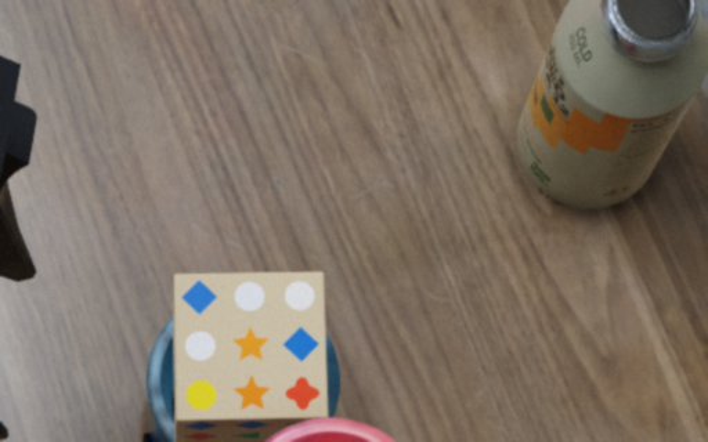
### Please determine whether point (458, 303) is closer to the camera than point (314, 322). Return a boolean.
false

### Report the depth value at the bottle at pixel (575, 144). Tell me briefly.
Along the camera's viewing axis, the bottle at pixel (575, 144) is 120 cm out.

### Next, the distance between the bottle at pixel (575, 144) and point (595, 198). Tell me briefly.
The estimated distance from point (595, 198) to the bottle at pixel (575, 144) is 6 cm.

### how far is it point (458, 303) to point (314, 322)
Tell me briefly.
The vector from point (458, 303) to point (314, 322) has a length of 23 cm.

### How far away from the viewer does point (112, 258) sit? Tell me briefly.
Point (112, 258) is at a depth of 126 cm.

### Checking: how far is point (595, 198) from my camera right now? Tell me briefly.
Along the camera's viewing axis, point (595, 198) is 126 cm out.

